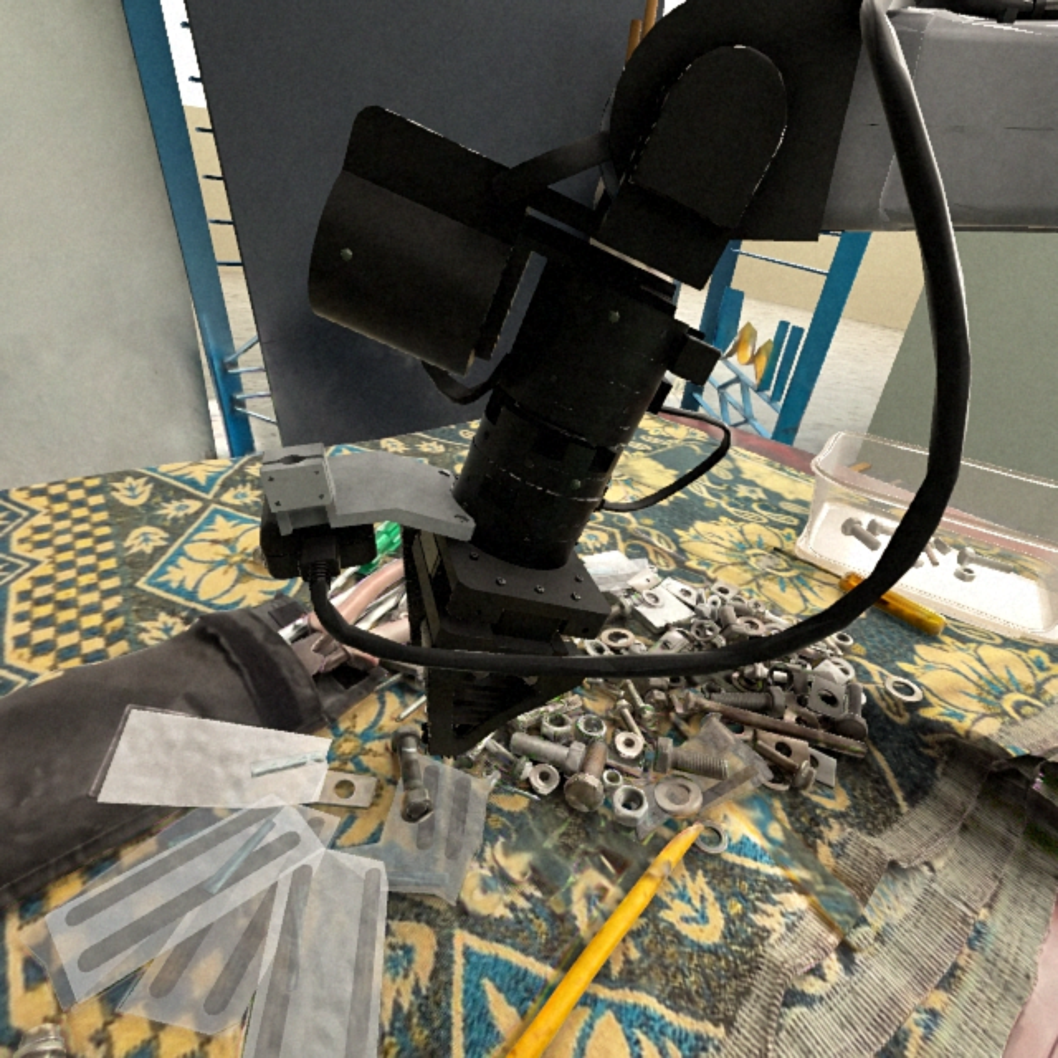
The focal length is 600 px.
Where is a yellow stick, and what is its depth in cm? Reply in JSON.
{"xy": [564, 1005], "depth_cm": 23.0}
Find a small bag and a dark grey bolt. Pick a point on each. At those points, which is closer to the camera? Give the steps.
Small bag: pixel (324, 915), depth ~ 25.2 cm
Dark grey bolt: pixel (412, 794), depth ~ 28.7 cm
Comparison: 25.2 < 28.7
Closer to the camera: small bag
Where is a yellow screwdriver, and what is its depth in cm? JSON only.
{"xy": [934, 622], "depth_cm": 47.5}
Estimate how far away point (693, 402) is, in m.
1.725
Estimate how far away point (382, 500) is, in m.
0.221
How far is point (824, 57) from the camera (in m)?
0.158
